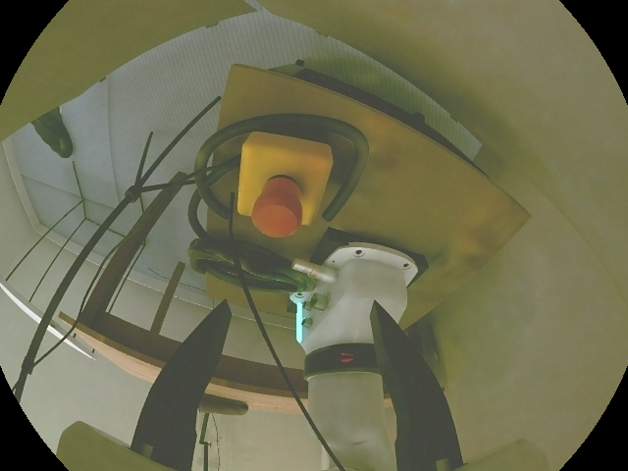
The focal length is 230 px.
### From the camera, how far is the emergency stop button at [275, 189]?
Estimated at 16.1cm.

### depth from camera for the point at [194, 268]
Looks like 29.5cm.

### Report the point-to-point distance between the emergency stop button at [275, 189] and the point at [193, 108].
Around 79.4cm, point to point.

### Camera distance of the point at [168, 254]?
I'd say 124.0cm.

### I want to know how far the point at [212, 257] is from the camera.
It's about 30.0cm away.

